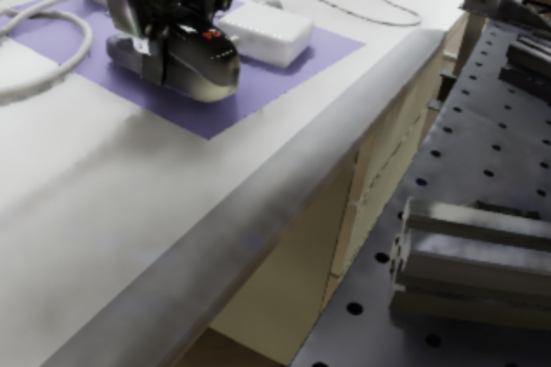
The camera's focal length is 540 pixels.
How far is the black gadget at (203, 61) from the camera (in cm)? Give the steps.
Actual span ≈ 5.9 cm
Edge pixels: (201, 100), (207, 19)
Apparent span = √((207 − 201)² + (100 − 19)²) = 81 px
Distance = focal length × actual span ÷ apparent span = 540 × 5.9 ÷ 81 = 39.3 cm
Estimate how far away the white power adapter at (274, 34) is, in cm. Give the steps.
Actual span ≈ 7.4 cm
Edge pixels: (234, 10), (301, 51)
Apparent span = √((301 − 234)² + (51 − 10)²) = 79 px
Distance = focal length × actual span ÷ apparent span = 540 × 7.4 ÷ 79 = 50.6 cm
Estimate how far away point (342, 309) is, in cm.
18.1
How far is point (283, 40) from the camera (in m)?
0.463
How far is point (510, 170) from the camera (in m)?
0.281
